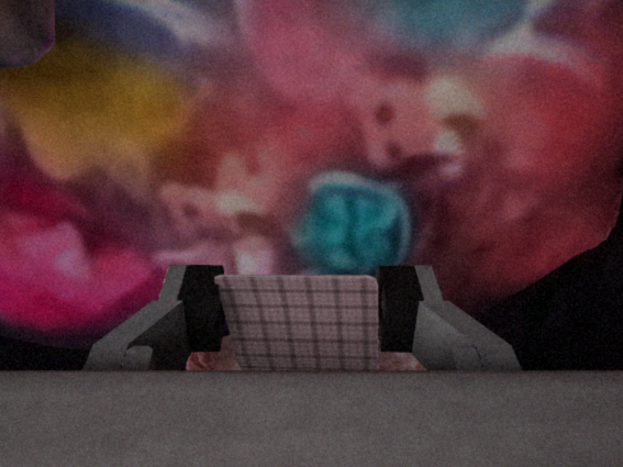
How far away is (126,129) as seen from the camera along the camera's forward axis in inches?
8.54

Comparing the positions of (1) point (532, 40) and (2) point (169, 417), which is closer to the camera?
(2) point (169, 417)

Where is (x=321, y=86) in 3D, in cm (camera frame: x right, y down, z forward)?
(0.3, -5.0, 19.5)

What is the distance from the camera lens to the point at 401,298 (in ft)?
0.48

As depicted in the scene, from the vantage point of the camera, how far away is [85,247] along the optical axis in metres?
0.25

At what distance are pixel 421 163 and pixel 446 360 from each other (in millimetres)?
85

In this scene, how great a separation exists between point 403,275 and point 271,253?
0.356ft

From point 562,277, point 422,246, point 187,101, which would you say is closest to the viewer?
point 187,101

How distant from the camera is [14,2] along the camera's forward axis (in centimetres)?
14.8

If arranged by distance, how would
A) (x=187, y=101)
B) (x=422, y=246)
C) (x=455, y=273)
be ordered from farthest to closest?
1. (x=455, y=273)
2. (x=422, y=246)
3. (x=187, y=101)

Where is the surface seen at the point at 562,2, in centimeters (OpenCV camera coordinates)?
(6.5, -6.0, 15.1)

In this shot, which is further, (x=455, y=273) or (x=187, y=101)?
(x=455, y=273)

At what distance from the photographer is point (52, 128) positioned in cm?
21.4

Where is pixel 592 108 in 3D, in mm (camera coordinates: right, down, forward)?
(88, -40, 185)

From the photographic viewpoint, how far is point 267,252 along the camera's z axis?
0.26m

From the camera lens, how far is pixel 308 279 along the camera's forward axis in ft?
0.48

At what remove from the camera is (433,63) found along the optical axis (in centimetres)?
17.6

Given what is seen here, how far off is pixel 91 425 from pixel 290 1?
125mm

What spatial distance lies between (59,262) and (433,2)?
0.609 feet

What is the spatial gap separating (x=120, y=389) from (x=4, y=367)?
0.810 feet

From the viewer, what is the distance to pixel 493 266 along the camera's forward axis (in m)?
0.26

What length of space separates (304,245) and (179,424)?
144 mm

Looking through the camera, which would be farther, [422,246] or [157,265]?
[157,265]
